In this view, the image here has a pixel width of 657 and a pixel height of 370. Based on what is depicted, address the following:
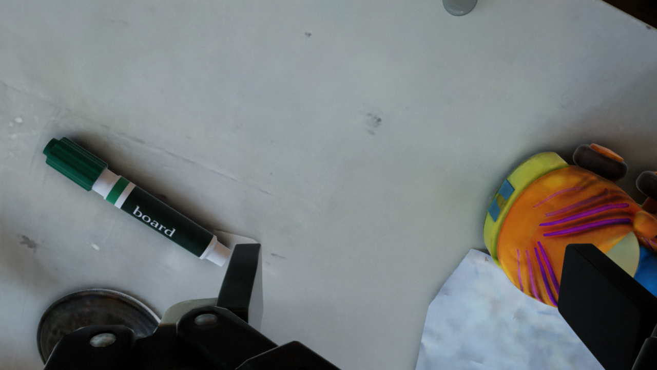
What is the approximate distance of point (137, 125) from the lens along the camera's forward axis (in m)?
0.341

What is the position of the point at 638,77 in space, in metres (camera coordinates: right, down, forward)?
(0.177, -0.061, 0.325)

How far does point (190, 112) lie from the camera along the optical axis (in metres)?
0.338

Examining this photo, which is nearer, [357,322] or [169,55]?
[169,55]

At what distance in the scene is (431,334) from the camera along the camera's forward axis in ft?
1.289

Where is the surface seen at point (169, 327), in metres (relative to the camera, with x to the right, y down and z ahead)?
(-0.033, 0.030, 0.119)

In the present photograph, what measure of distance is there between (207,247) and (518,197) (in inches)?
7.42

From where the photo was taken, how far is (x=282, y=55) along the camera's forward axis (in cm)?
32.4

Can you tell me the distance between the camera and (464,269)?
0.373 meters

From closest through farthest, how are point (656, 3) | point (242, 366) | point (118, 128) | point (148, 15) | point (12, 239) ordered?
1. point (242, 366)
2. point (148, 15)
3. point (118, 128)
4. point (12, 239)
5. point (656, 3)

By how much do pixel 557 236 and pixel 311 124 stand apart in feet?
0.495

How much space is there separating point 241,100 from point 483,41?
0.142 m

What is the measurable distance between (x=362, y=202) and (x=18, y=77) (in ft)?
0.708

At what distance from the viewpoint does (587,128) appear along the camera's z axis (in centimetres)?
33.7

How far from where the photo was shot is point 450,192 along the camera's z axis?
355 millimetres

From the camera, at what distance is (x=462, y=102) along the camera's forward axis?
1.091 ft

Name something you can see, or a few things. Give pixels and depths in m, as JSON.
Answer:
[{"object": "green marker", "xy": [170, 226], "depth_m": 0.348}]

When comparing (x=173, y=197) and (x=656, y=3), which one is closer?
(x=173, y=197)
